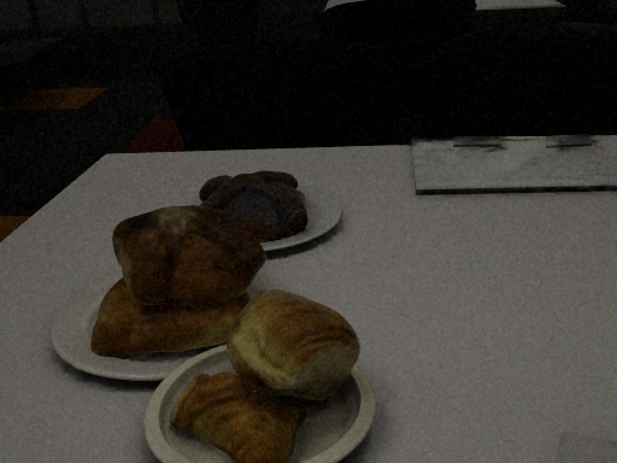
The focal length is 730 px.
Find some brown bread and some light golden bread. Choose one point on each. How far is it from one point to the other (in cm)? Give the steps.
Brown bread: at (198, 270), depth ≈ 54.5 cm
Light golden bread: at (299, 332), depth ≈ 43.1 cm
Gap in the image plane ≈ 8.3 cm
Depth gap = 54.5 - 43.1 = 11.4 cm
Distance = √(gap in the image plane² + depth gap²) = √(8.3² + 11.4²) = 14.1 cm
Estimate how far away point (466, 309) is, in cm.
59.5
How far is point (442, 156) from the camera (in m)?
0.933
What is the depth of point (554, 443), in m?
0.444
